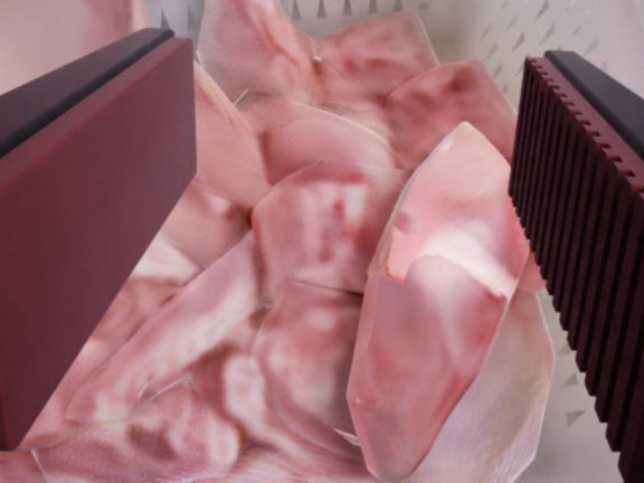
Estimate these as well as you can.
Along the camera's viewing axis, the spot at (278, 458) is 23.9 cm out.
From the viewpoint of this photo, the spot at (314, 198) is 23.3 cm away.
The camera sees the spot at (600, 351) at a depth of 7.3 cm.
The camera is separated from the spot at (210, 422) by 23.2 cm.
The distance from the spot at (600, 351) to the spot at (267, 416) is 17.5 cm.
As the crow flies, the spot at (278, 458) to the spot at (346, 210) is 7.6 cm.
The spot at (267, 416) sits 23.8 cm from the camera.
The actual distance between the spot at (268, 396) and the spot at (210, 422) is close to 1.8 cm.
